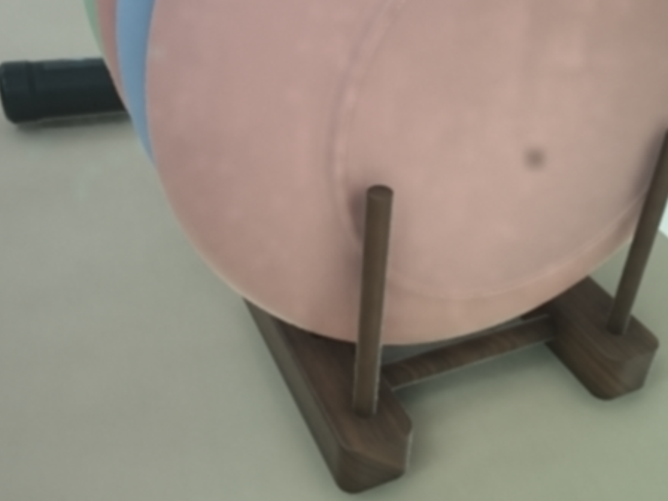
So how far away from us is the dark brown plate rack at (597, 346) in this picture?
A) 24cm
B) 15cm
A) 24cm

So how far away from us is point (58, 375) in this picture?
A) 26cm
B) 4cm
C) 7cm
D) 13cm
A) 26cm

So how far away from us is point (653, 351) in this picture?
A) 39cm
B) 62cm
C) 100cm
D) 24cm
D) 24cm

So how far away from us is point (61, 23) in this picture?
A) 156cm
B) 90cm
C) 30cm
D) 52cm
D) 52cm

